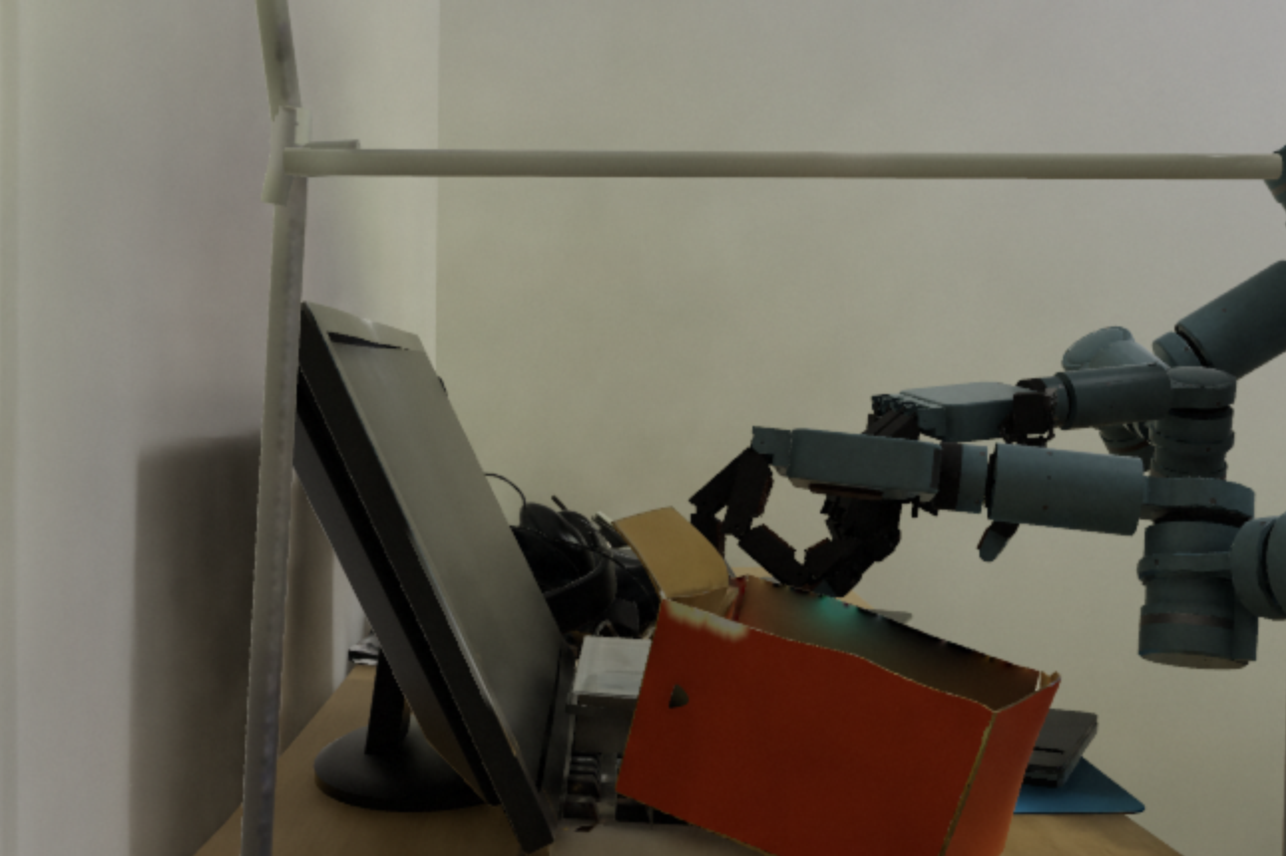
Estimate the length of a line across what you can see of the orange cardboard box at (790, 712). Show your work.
Actual span ≈ 19.3 cm
Opposite edges: (649, 651), (1014, 808)
Span in pixels = sqrt((1014 - 649)^2 + (808 - 651)^2) = 397 px
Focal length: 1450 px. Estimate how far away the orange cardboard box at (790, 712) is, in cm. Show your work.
Depth = focal length * actual span / span in pixels = 1450 * 19.3 / 397 = 70.5 cm
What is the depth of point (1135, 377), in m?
1.18
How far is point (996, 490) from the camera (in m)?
0.87
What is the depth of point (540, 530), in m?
1.32
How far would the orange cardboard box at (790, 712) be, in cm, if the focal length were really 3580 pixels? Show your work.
Depth = focal length * actual span / span in pixels = 3580 * 19.3 / 397 = 174.0 cm
